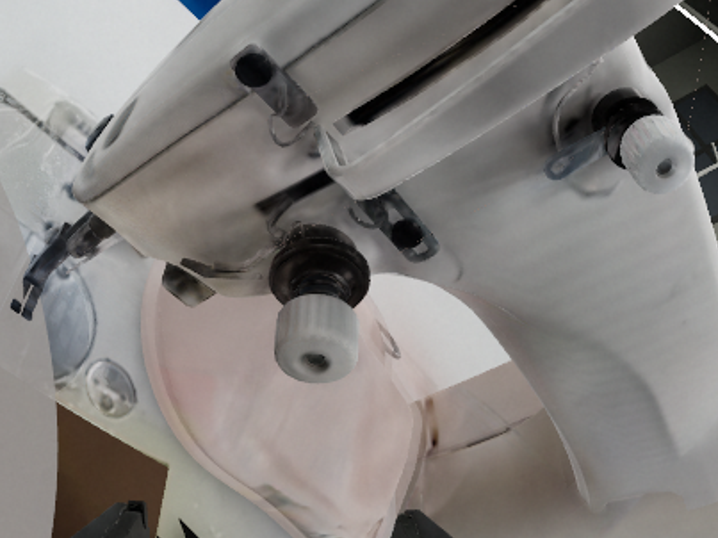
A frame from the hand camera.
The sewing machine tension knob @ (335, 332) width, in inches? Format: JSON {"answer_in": 0.7}
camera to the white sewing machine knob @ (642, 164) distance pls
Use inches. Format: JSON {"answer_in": 4.0}
